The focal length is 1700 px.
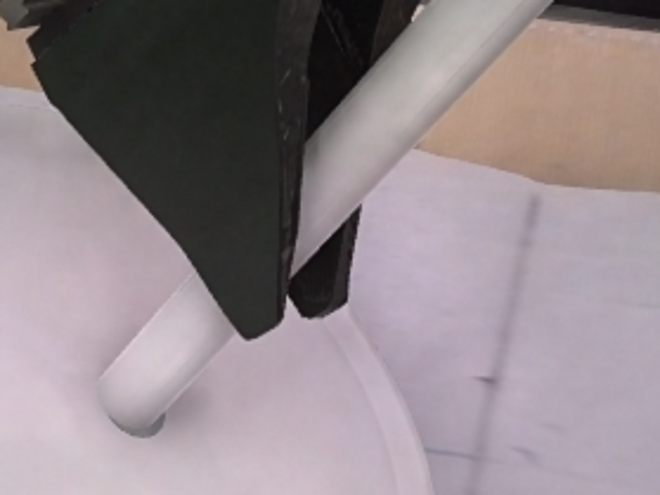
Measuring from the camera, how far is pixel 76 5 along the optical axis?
38.0cm

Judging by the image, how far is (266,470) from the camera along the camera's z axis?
18.39 inches

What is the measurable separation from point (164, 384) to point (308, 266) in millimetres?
51

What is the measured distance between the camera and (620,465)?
582mm

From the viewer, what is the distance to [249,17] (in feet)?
1.180

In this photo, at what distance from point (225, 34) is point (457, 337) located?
0.895ft

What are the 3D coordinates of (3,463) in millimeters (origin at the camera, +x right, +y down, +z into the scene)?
(-80, 53, 414)

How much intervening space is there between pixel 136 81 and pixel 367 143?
0.054 m

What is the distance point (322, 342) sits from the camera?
0.517m

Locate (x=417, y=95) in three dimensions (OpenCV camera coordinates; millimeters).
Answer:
(18, -32, 365)

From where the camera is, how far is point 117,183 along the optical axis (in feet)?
1.659

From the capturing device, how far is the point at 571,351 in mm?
611

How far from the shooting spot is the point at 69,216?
48.4 centimetres

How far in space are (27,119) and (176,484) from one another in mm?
124

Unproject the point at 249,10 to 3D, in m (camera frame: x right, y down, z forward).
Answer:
(-0.017, -0.050, 0.359)

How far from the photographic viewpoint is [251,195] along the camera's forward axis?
1.263 feet

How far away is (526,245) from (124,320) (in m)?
0.217
